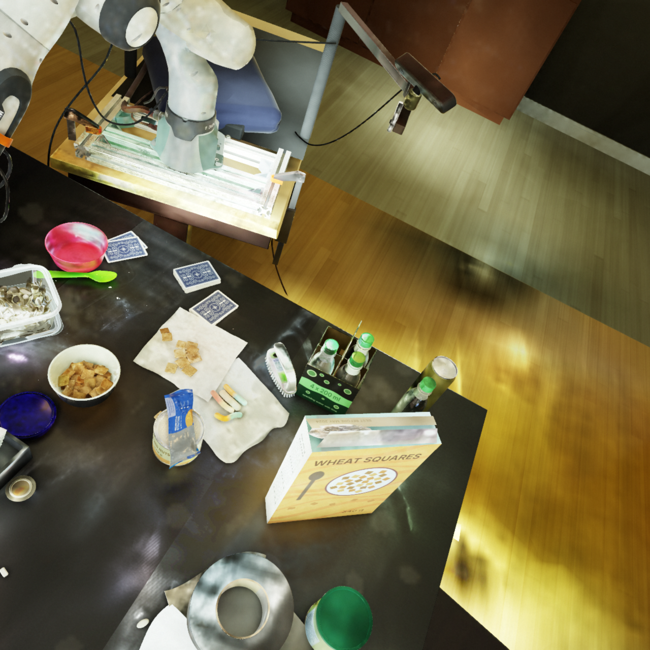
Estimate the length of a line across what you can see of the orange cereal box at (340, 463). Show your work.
True size ≈ 23.4 cm
Endpoints: (278, 470), (430, 454)
Size in pixels = √((430 - 278)² + (470 - 454)²) = 153 px
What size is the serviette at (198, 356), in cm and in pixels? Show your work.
True size ≈ 16.4 cm
Endpoints: (156, 332), (226, 373)
Size in pixels = √((226 - 156)² + (373 - 332)²) = 81 px
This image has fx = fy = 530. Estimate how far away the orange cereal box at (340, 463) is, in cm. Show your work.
Distance from the camera = focal length × true size / size in pixels = 530 × 23.4 / 153 = 81.1 cm
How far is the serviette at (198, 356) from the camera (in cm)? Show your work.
Distance from the camera = focal length × true size / size in pixels = 530 × 16.4 / 81 = 107.3 cm
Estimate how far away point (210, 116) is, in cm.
128.9
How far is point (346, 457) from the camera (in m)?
0.734
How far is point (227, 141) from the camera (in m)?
1.512
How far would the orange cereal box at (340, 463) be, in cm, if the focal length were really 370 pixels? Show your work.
Distance from the camera = focal length × true size / size in pixels = 370 × 23.4 / 153 = 56.6 cm
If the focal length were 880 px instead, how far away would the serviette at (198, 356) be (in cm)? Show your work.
Distance from the camera = focal length × true size / size in pixels = 880 × 16.4 / 81 = 178.2 cm
